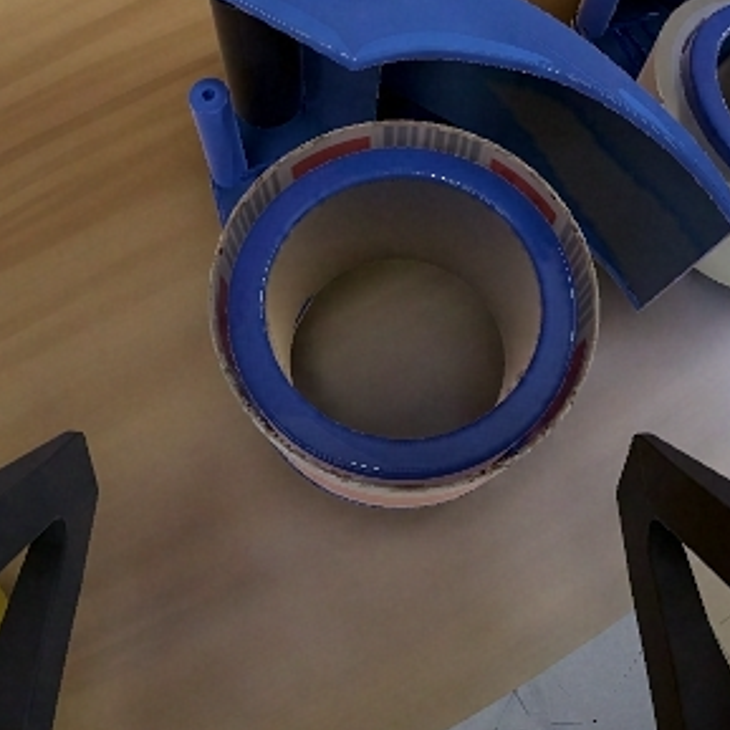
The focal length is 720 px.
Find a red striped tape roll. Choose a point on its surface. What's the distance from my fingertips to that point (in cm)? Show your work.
Where the fingertips would meet: at (356, 468), depth ~ 11.3 cm
Red striped tape roll: at (567, 223), depth ~ 14.9 cm
Ahead = object depth - fingertip depth = 14.9 - 11.3 = 3.6 cm
Right of the fingertips ~ 4.2 cm
Down from the fingertips ~ -4.2 cm
Straight-line distance = sqrt(ahead**2 + right**2 + down**2) = sqrt(3.6**2 + 4.2**2 + (-4.2)**2) = 6.9 cm
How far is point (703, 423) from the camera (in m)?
0.191
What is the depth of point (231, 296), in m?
0.145
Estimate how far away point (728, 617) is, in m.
0.864
